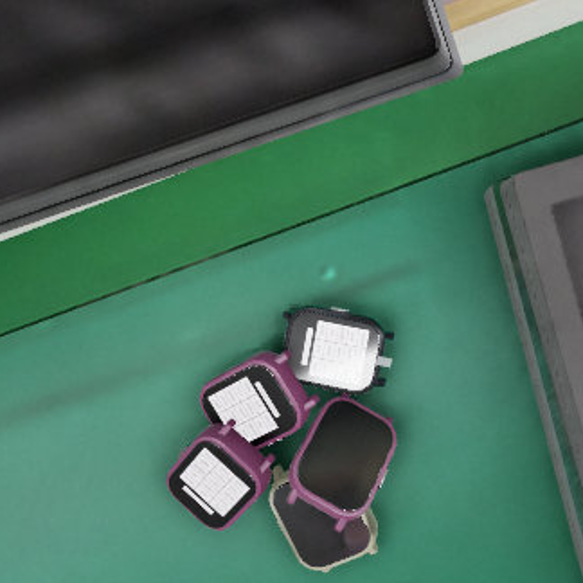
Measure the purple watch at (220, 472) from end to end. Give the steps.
True size ≈ 4.1 cm
Opposite edges: (190, 442), (251, 504)
Apparent size = √((251 − 190)² + (504 − 442)²) = 87 px
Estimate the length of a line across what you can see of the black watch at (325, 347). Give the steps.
True size ≈ 4.8 cm
Opposite edges: (284, 342), (383, 356)
Apparent size = √((383 − 284)² + (356 − 342)²) = 100 px
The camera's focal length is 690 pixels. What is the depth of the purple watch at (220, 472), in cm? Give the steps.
Depth = focal length × true size ÷ apparent size = 690 × 4.1 ÷ 87 = 32.5 cm
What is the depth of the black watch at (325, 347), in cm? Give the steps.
Depth = focal length × true size ÷ apparent size = 690 × 4.8 ÷ 100 = 33.1 cm
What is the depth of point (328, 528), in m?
0.33
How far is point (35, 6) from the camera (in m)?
0.07
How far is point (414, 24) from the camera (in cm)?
6.6
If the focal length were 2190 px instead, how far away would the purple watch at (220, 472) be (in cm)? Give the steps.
Depth = focal length × true size ÷ apparent size = 2190 × 4.1 ÷ 87 = 103.2 cm
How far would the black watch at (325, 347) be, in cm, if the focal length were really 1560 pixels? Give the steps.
Depth = focal length × true size ÷ apparent size = 1560 × 4.8 ÷ 100 = 74.9 cm
